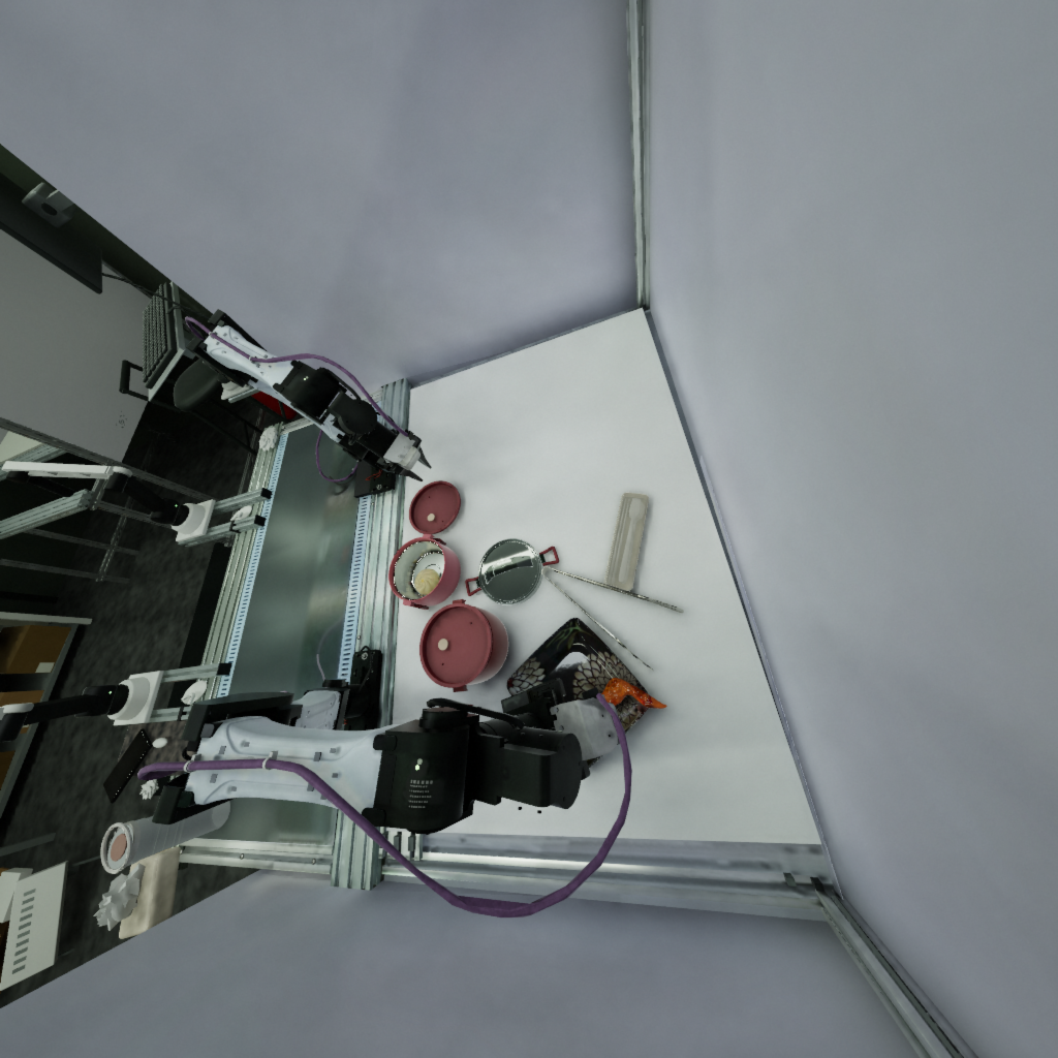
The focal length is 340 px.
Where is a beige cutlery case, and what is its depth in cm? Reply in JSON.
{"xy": [630, 538], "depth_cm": 66.9}
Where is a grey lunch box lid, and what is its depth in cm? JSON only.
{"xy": [507, 562], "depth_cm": 70.3}
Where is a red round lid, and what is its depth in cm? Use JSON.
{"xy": [464, 655], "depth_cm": 62.1}
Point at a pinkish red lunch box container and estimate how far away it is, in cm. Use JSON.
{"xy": [403, 560], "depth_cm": 79.8}
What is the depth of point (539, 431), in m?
0.858
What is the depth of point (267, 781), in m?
0.290
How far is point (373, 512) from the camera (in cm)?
94.3
